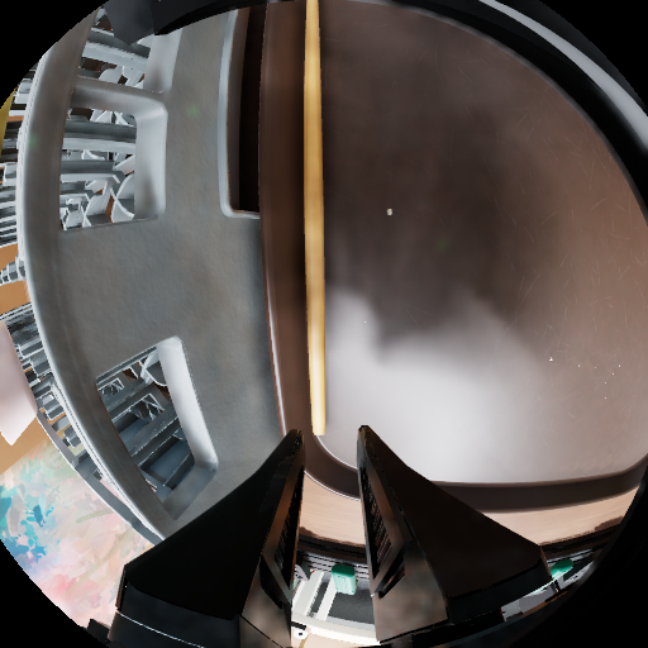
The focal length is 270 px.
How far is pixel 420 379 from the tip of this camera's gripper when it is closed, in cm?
4.9

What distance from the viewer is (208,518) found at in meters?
0.037

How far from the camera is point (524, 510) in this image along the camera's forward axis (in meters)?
0.104

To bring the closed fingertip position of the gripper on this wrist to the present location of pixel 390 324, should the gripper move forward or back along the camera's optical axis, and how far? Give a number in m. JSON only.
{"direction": "forward", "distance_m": 0.018}

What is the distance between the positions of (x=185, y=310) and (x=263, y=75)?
99 millimetres

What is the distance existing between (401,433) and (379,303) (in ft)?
0.232

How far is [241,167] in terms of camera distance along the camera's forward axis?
0.111m

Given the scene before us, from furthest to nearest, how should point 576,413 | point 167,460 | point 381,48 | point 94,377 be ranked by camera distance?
point 167,460
point 576,413
point 381,48
point 94,377

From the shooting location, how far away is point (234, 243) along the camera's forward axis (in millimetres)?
93

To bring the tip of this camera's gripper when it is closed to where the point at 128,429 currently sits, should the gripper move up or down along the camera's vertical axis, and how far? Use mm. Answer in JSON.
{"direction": "down", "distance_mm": 57}

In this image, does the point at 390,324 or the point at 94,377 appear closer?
the point at 94,377

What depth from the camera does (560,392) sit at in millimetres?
93

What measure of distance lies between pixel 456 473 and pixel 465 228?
13.2 centimetres

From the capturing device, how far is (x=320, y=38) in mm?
72

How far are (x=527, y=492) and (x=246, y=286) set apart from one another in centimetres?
20.1

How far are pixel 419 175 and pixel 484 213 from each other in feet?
0.094

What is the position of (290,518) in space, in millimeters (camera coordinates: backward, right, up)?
(-68, -10, -61)

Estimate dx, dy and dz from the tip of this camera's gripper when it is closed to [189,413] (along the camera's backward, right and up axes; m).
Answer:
(0.007, -0.053, 0.011)

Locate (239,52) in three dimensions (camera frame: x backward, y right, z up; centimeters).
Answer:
(-8.1, -4.3, 13.9)

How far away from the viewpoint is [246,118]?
10.1cm

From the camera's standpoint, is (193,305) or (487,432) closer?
(193,305)

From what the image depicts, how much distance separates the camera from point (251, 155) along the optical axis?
0.352ft

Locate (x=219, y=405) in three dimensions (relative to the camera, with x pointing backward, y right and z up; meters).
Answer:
(-0.095, -0.040, -0.032)

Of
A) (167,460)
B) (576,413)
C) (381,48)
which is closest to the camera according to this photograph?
(381,48)

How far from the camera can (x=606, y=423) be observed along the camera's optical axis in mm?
85

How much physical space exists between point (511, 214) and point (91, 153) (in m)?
0.244

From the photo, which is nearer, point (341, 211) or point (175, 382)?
point (175, 382)
